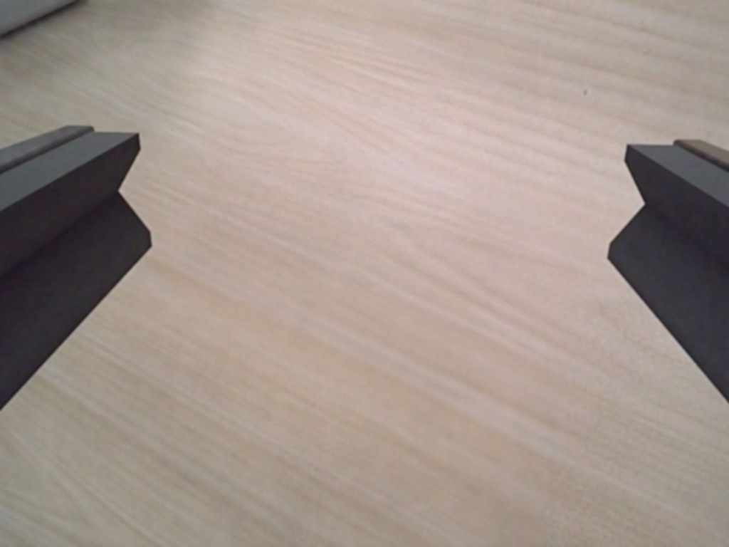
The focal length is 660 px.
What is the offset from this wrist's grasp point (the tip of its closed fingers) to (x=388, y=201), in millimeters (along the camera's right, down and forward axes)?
(8, -15, 180)

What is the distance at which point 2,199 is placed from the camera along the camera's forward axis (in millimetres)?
69

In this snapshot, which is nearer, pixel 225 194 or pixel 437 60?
pixel 437 60

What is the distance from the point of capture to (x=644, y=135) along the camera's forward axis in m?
0.269

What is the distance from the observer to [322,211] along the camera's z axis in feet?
1.009

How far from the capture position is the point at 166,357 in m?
0.319

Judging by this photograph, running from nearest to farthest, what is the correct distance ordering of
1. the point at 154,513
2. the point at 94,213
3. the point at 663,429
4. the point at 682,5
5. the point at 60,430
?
the point at 94,213 → the point at 663,429 → the point at 682,5 → the point at 154,513 → the point at 60,430

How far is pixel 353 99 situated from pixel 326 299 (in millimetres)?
97

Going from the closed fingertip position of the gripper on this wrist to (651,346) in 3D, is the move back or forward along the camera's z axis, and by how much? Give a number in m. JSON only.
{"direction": "forward", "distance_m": 0.136}

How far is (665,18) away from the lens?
0.902 feet

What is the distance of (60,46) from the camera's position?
1.231 feet

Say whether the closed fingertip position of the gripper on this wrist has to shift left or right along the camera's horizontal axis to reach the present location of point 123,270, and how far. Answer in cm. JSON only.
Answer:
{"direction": "left", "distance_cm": 3.9}

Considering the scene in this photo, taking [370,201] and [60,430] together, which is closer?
[370,201]

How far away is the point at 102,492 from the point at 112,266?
0.862ft

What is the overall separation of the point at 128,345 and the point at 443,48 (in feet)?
0.687

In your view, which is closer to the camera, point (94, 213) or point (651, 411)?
point (94, 213)

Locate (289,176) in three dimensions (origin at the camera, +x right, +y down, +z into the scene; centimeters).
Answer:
(-3.6, -4.7, 31.6)

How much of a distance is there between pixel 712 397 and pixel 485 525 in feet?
0.328

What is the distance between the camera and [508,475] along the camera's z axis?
10.34 inches

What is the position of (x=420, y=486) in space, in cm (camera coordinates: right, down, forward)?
(2.3, 8.9, 27.2)

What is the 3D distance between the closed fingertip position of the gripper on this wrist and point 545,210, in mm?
174

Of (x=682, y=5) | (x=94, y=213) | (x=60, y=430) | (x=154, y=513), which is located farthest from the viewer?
(x=60, y=430)

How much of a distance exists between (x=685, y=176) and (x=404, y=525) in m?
0.223

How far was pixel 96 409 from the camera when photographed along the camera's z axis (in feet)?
1.070

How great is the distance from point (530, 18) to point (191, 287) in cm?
20.2

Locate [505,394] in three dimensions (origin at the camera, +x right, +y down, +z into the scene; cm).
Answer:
(5.8, 5.0, 26.8)

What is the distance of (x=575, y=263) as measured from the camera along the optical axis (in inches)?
10.59
